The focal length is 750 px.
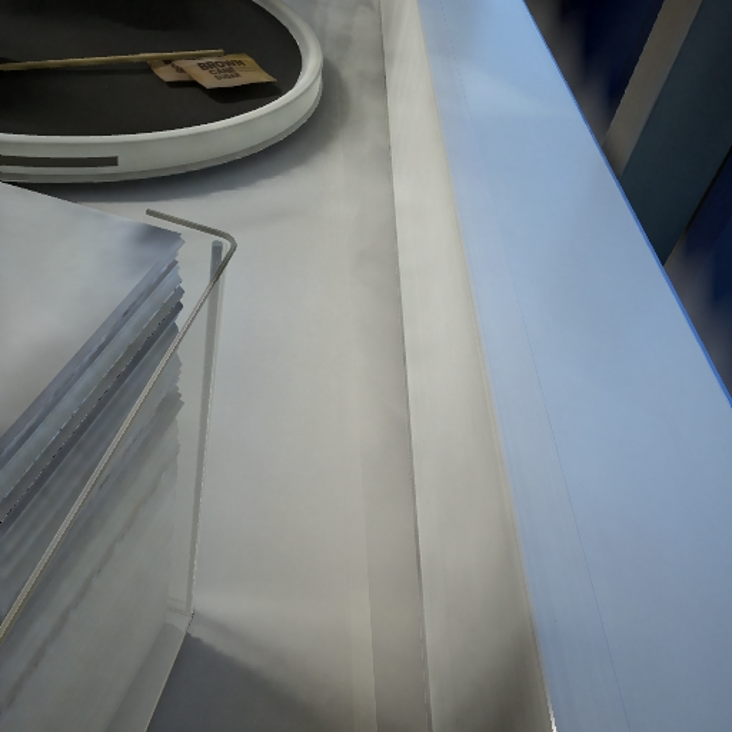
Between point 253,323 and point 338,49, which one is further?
point 338,49

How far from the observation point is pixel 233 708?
0.853 feet

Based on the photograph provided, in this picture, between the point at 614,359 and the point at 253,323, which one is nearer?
the point at 614,359

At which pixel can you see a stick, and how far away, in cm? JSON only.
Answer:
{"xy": [100, 62], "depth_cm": 55.4}

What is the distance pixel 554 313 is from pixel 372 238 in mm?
226

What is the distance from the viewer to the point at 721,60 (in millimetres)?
378

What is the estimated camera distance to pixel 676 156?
41.3cm

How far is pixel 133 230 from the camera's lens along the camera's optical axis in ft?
0.484

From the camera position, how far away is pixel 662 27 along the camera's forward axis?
39.4 cm

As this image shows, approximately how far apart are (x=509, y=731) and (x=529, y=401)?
0.103 m

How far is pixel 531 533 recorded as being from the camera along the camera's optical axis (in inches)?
8.32

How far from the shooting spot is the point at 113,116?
511 millimetres

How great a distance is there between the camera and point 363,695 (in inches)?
10.72

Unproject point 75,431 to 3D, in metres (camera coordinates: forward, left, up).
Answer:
(0.136, 0.053, -0.012)

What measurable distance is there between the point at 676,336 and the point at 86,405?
239 millimetres

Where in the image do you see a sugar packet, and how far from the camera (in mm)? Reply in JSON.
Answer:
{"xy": [226, 73], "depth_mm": 573}

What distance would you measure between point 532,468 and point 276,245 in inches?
11.22

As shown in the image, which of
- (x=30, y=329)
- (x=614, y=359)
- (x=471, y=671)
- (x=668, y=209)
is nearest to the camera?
(x=30, y=329)

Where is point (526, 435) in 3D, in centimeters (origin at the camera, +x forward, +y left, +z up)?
(24.0, -5.2, -2.2)
